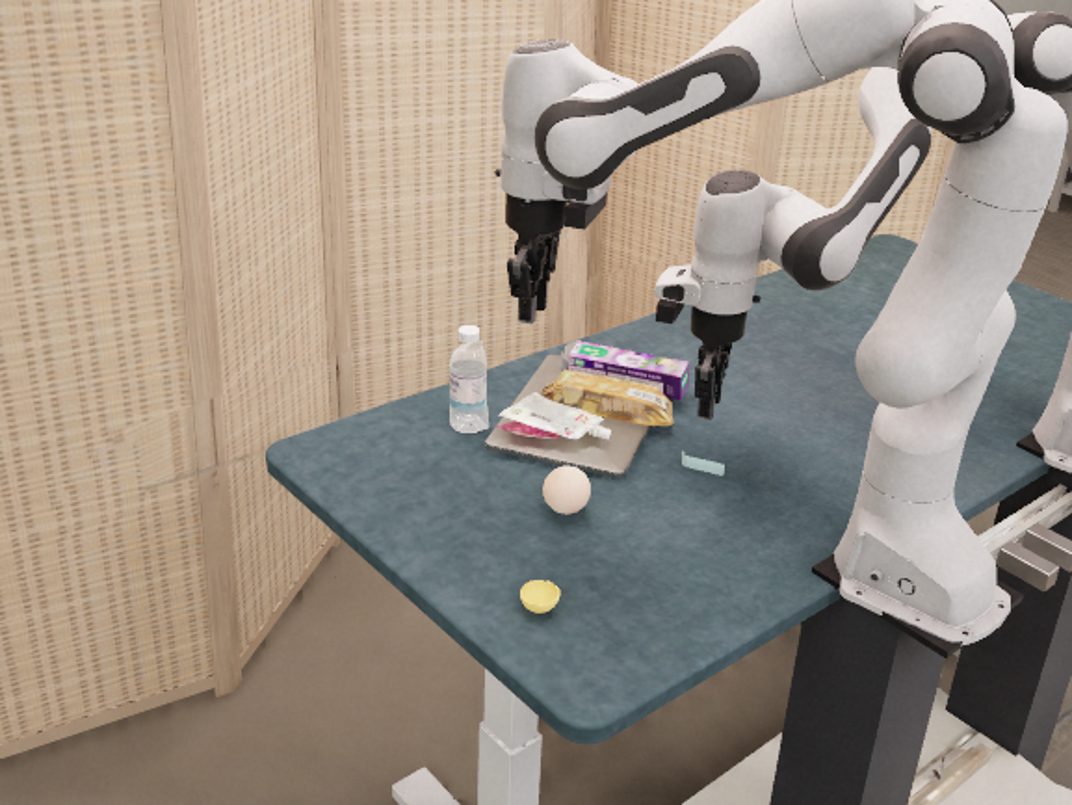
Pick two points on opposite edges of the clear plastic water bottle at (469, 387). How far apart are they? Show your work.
Actual size ≈ 13.7 cm
Endpoints: (469, 343), (469, 432)
Size in the image = 432 − 343 = 89 px
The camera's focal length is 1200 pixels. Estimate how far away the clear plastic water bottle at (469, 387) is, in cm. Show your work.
Depth = focal length × actual size ÷ size in the image = 1200 × 13.7 ÷ 89 = 184.7 cm
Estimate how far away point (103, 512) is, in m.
2.005
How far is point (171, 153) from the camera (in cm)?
181.2
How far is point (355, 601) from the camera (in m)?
2.562
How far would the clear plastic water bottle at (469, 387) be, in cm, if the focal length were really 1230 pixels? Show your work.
Depth = focal length × actual size ÷ size in the image = 1230 × 13.7 ÷ 89 = 189.3 cm
